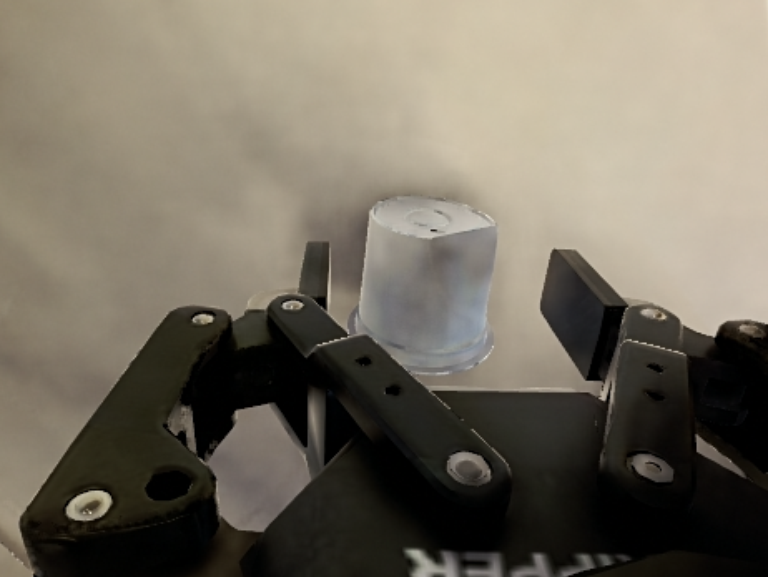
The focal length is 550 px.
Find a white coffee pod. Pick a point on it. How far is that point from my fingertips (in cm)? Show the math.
Where the fingertips would meet: pixel (433, 265), depth: about 17.4 cm
White coffee pod: pixel (419, 318), depth: about 16.9 cm
Ahead = object depth - fingertip depth = 16.9 - 17.4 = -0.5 cm
Right of the fingertips: about -0.5 cm
Down from the fingertips: about 1.6 cm
Distance = sqrt(ahead^2 + right^2 + down^2) = sqrt((-0.5)^2 + (-0.5)^2 + 1.6^2) = 1.7 cm
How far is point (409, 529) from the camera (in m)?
0.07
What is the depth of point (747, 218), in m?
0.20
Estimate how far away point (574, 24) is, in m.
0.16
